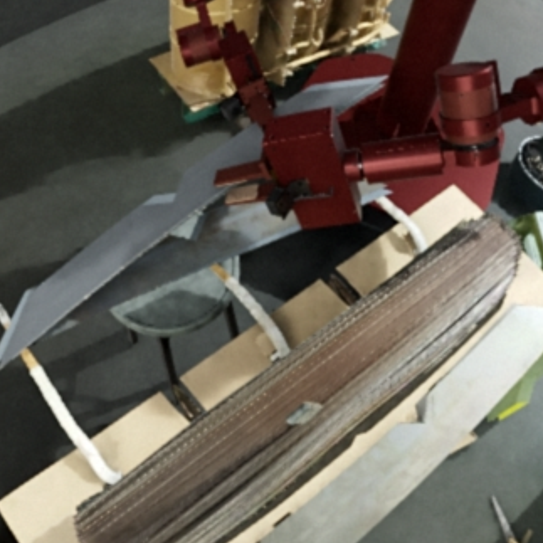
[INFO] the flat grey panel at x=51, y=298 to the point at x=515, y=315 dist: 62 centimeters
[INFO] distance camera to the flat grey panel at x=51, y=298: 63 centimeters
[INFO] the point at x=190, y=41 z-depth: 83 centimeters
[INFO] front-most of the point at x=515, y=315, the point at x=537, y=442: The point at x=515, y=315
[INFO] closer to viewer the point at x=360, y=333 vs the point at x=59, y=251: The point at x=360, y=333
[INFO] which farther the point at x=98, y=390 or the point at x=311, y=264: The point at x=311, y=264
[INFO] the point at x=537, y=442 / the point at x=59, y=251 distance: 133 centimeters
